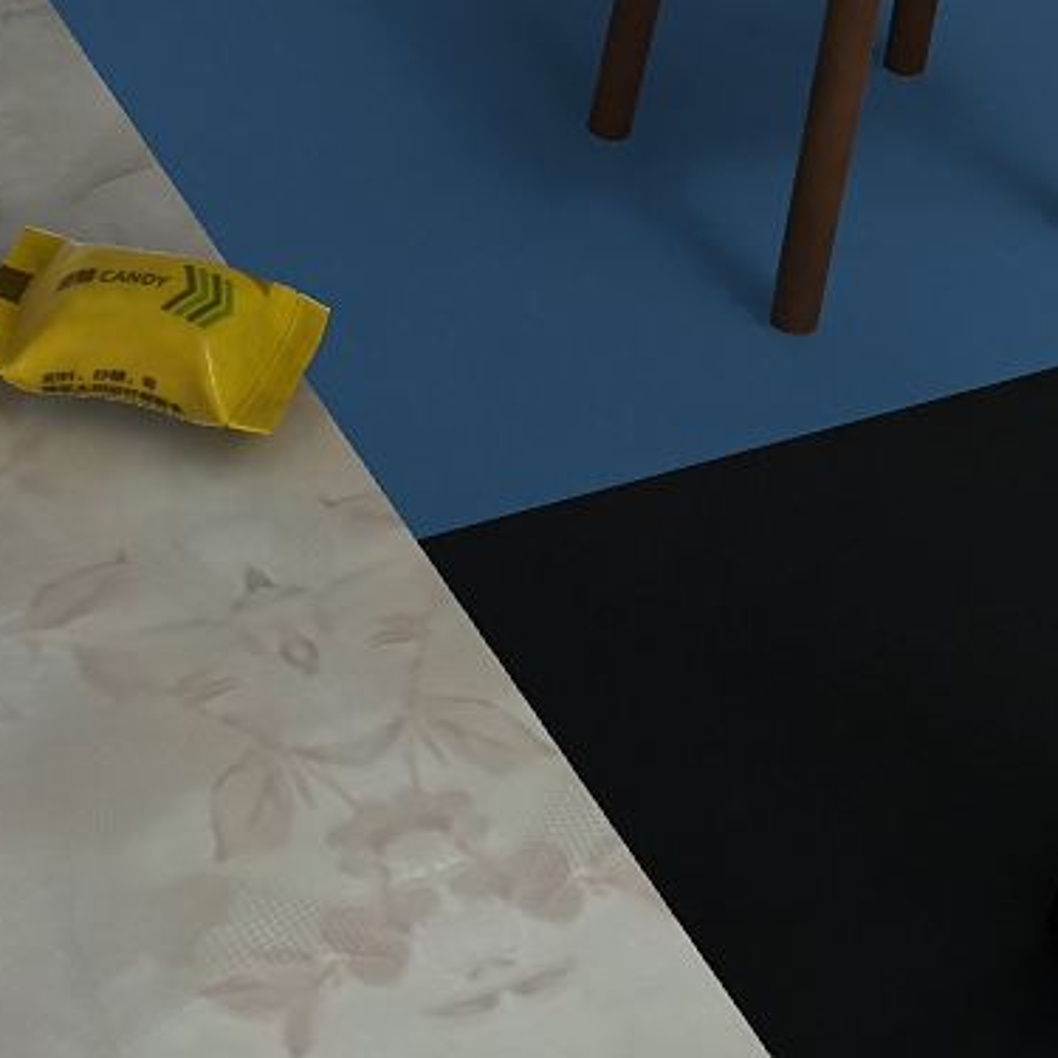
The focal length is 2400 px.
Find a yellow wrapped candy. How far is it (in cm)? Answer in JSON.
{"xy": [40, 339], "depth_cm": 33.1}
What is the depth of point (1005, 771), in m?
0.76
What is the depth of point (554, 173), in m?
1.47
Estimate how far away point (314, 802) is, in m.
0.28
